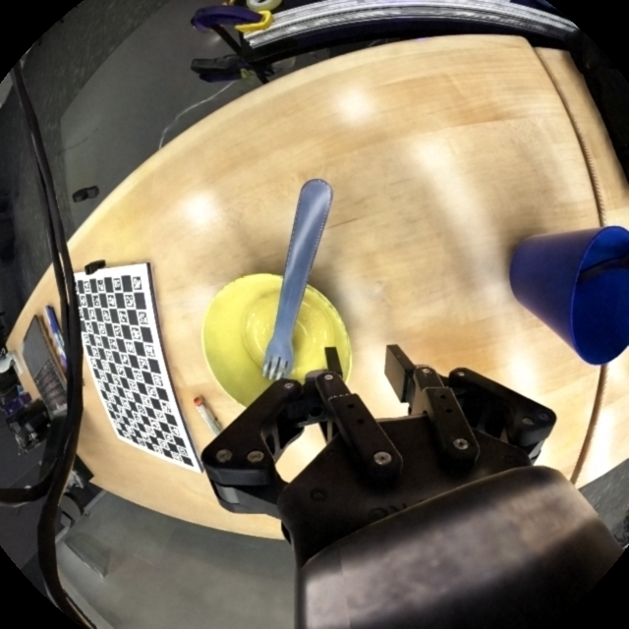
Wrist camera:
What's the camera depth reading for the spot at pixel 255,251, in metres? A rough figure will do.
approx. 0.22 m

I want the depth gap: how far behind the blue-grey fork at 311,212 is the spot at pixel 107,213, in metres? A rough figure will do.
approx. 0.11 m

How far into the scene is the spot at pixel 248,271, counting from the camera, in metres? A rough figure will do.
approx. 0.23 m

From where this photo was taken, how far away is the spot at pixel 354,23, in metres? A rough figure will do.
approx. 0.16 m

Of the spot at pixel 173,574 and the spot at pixel 258,465, which one is farther from the camera?
the spot at pixel 173,574

